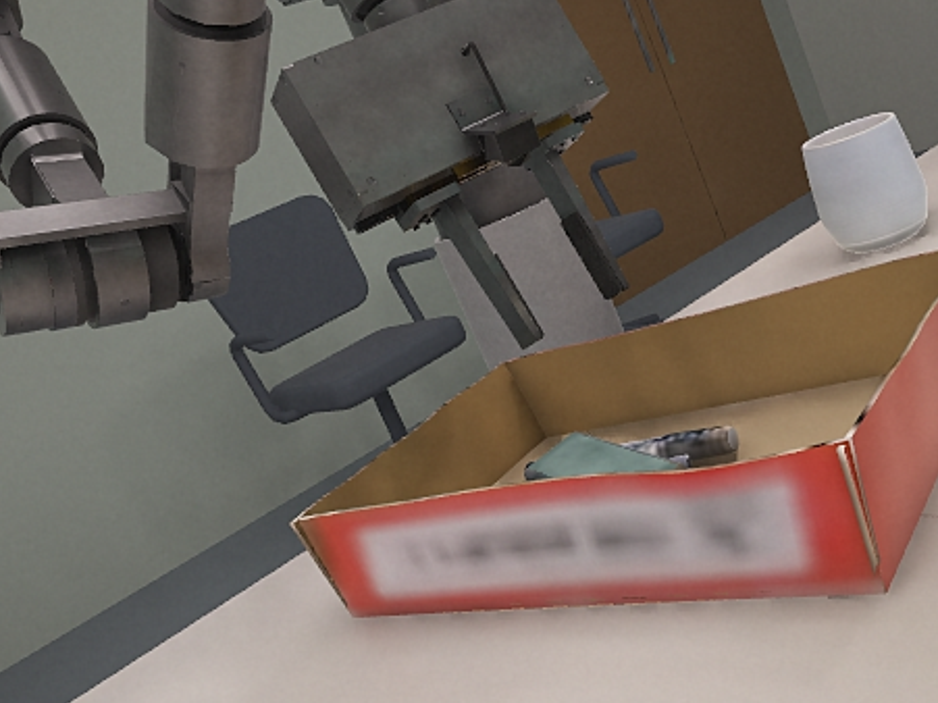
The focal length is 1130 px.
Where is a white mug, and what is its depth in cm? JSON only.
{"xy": [853, 157], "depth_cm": 94.1}
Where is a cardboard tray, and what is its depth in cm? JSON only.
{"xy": [791, 377], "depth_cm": 70.6}
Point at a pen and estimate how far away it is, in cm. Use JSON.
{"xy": [685, 441], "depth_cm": 65.5}
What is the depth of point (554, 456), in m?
0.63
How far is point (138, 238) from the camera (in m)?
0.74
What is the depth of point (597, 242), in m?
0.64
